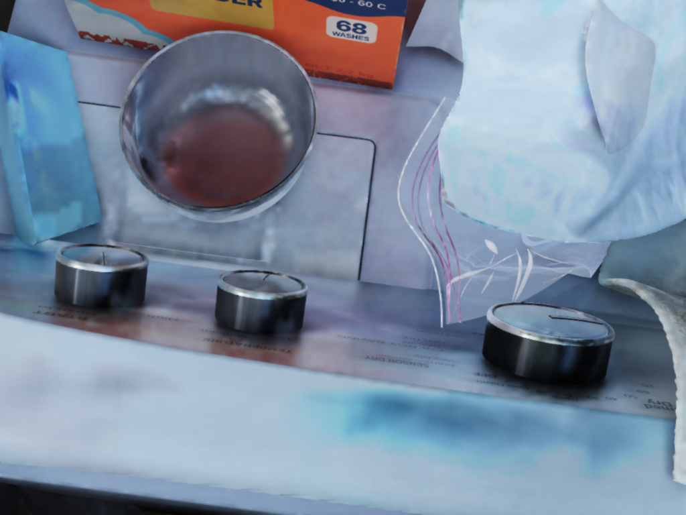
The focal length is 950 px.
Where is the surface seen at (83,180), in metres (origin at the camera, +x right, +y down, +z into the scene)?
(-0.170, -0.051, 0.618)

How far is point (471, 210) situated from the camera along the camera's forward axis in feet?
1.80

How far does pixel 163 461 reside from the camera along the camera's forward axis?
1.406 ft

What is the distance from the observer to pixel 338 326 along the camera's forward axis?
1.662ft

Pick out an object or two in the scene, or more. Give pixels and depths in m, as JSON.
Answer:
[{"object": "start knob", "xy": [126, 279], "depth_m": 0.483}, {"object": "steel bowl", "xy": [260, 127], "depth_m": 0.642}, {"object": "temperature knob", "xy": [262, 290], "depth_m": 0.478}]

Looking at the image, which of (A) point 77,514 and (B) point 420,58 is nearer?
(B) point 420,58

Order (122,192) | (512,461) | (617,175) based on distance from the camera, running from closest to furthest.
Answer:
(512,461) → (617,175) → (122,192)

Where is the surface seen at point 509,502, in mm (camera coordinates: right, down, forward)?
(74, 109, 423)

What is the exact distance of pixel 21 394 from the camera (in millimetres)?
437

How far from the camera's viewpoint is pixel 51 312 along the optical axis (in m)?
0.46

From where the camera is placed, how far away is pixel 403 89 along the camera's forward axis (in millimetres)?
660

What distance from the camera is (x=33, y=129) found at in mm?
601

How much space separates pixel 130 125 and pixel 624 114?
30.8 cm

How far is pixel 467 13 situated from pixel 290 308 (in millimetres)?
194

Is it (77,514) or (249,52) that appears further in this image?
(77,514)

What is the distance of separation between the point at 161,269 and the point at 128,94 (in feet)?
0.36

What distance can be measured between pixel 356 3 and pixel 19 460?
31.8 centimetres

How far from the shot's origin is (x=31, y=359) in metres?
0.44
